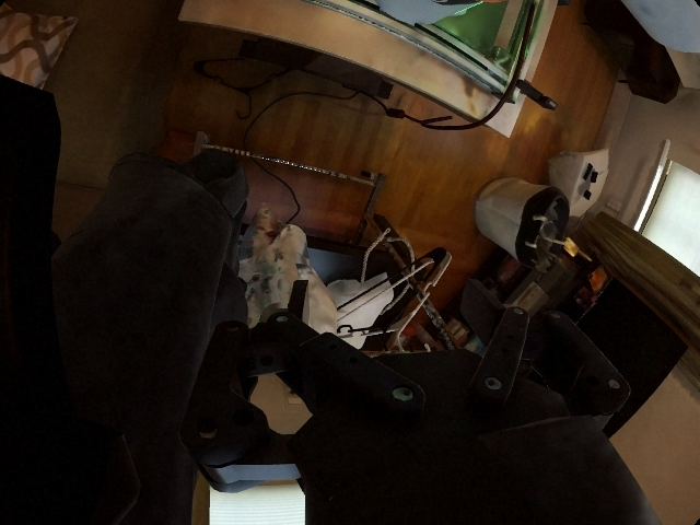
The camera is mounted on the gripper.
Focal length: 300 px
The real-world distance between the clothes rack at <365, 217> and the white hanger at <396, 328> is approximately 0.642m.
Taking the white hanger at <396, 328> as the reference, the spot at <531, 377> is farther away by 0.707m.
The clothes rack at <365, 217> appears at a camera distance of 1.195m.
In this image, the depth of the spot at <538, 219> is roughly 1.060m.
Along the camera's viewing axis, the spot at <78, 326> is 0.074m out.
